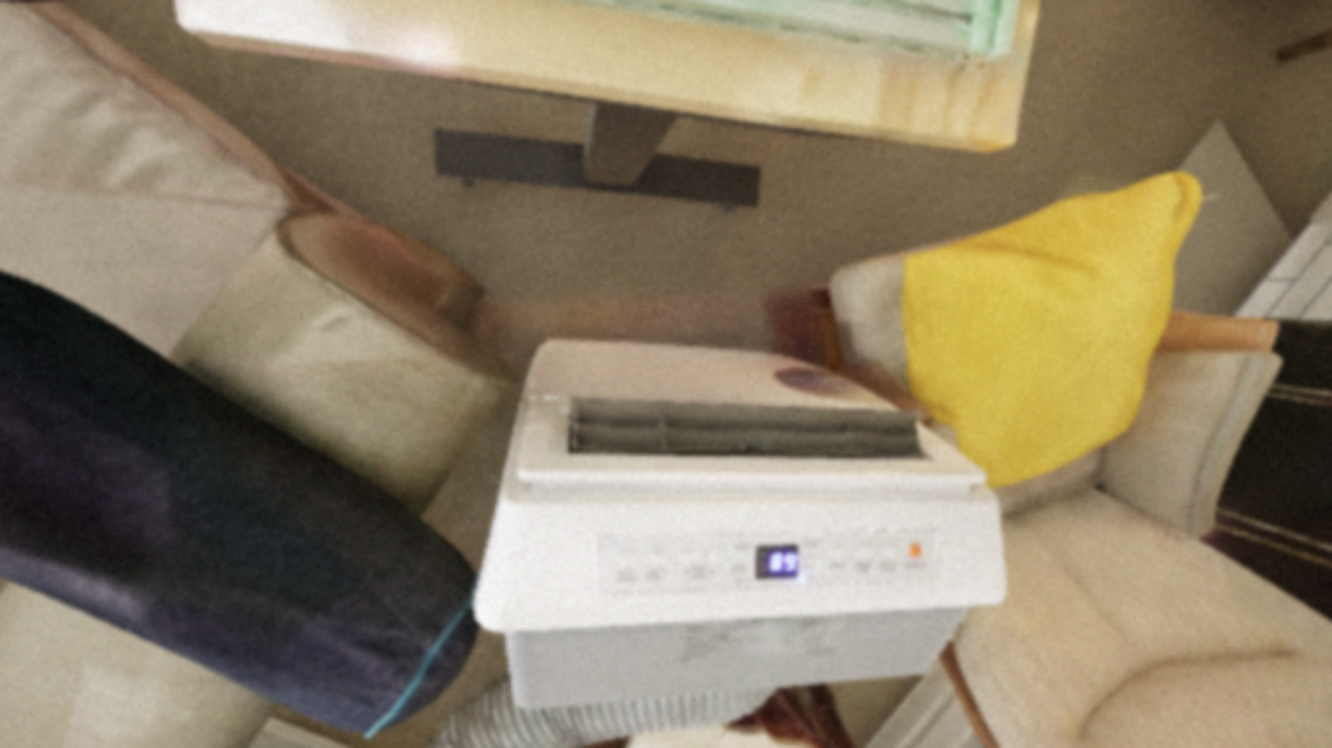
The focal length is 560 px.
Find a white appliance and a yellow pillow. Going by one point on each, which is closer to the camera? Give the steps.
White appliance: pixel (843, 532), depth ≈ 49.2 cm
Yellow pillow: pixel (1017, 376), depth ≈ 78.2 cm
Depths: 49.2 < 78.2
Closer: white appliance
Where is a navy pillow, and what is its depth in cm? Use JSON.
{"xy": [215, 535], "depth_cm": 37.1}
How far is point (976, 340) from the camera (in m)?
0.759
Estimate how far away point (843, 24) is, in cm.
40.2
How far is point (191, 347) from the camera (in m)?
0.485
